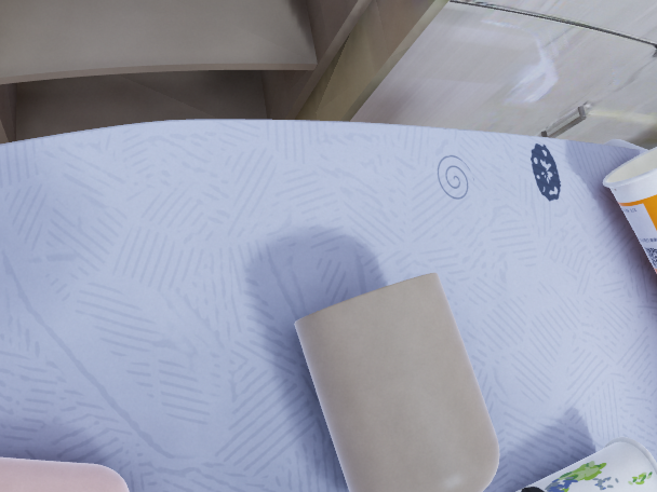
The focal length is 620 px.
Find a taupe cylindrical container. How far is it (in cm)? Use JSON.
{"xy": [407, 366], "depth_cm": 26.3}
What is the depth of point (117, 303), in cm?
29.6
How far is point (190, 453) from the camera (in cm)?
29.8
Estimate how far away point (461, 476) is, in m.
0.262
